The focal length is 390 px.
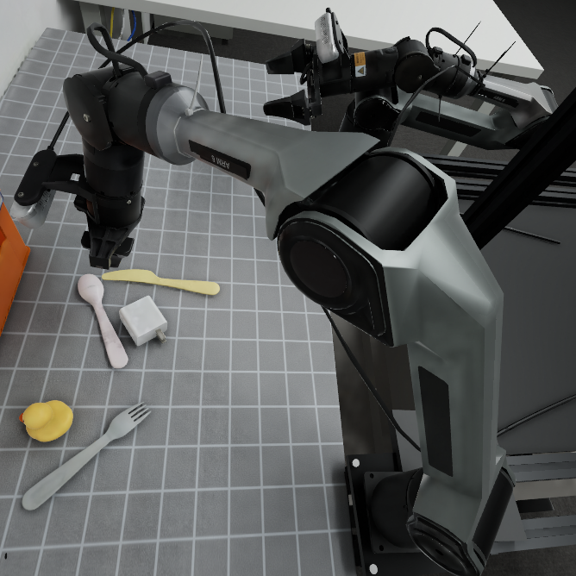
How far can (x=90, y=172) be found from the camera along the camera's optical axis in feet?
1.22

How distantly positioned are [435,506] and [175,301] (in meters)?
0.41

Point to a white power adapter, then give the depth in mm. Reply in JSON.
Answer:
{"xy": [137, 324], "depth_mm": 520}

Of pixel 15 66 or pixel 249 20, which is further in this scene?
pixel 249 20

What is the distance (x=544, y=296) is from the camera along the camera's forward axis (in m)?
0.75

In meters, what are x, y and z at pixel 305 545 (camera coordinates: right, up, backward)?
(0.019, -0.293, -0.461)

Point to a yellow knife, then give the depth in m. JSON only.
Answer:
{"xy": [200, 284], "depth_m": 0.596}

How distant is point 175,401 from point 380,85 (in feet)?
1.84

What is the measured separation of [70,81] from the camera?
0.30 metres

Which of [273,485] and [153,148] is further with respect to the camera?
[273,485]

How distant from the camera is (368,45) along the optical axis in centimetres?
111.0

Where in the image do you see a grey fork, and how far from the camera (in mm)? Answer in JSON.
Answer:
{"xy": [64, 472], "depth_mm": 438}

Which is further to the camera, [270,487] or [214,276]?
[214,276]

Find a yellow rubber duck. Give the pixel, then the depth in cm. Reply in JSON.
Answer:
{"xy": [46, 428], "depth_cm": 44.3}

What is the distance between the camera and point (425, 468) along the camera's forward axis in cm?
32.7

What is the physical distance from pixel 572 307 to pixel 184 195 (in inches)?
29.12

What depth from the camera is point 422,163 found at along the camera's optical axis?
23.3cm

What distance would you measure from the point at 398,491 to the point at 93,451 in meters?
0.34

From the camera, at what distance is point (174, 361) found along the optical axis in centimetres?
53.6

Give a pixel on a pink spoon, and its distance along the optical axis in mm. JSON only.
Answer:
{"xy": [86, 291], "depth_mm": 546}

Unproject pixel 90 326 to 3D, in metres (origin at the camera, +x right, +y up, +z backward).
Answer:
(-0.274, -0.053, -0.535)

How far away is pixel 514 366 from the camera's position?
2.155ft
